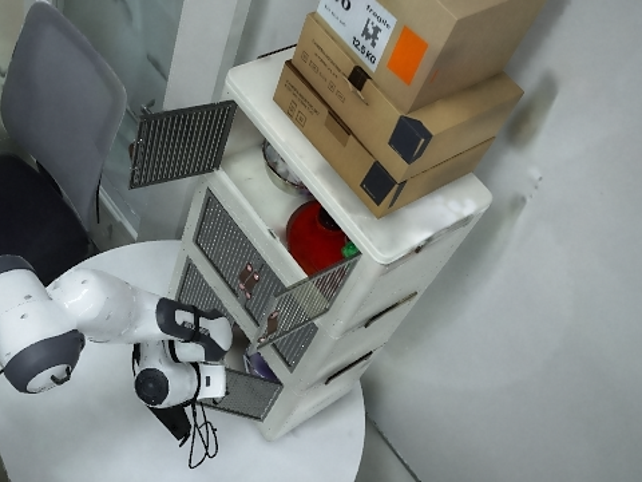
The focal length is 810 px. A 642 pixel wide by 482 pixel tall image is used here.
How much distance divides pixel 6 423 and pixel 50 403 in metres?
0.107

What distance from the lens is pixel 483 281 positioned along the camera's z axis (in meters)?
1.734

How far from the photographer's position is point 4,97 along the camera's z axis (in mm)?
2406

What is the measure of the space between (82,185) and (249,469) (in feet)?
3.080

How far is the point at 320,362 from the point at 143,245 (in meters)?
0.770

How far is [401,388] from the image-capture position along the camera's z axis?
2.114m

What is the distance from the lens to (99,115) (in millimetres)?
2139

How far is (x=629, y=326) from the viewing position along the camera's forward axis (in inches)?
58.94

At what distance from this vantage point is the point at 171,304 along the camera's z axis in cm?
136.3

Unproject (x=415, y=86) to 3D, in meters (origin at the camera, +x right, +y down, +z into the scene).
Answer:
(0.140, -0.230, 1.218)

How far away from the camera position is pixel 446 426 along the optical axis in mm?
2033

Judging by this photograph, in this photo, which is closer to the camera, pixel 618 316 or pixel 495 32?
pixel 495 32

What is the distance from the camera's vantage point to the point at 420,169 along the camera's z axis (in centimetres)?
133.6

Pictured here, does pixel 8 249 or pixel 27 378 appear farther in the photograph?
pixel 8 249

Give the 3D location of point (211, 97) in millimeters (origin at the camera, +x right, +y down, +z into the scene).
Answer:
(-269, -354, 1995)

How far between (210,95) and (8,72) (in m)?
0.743

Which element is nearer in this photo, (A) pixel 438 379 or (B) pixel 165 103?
(A) pixel 438 379
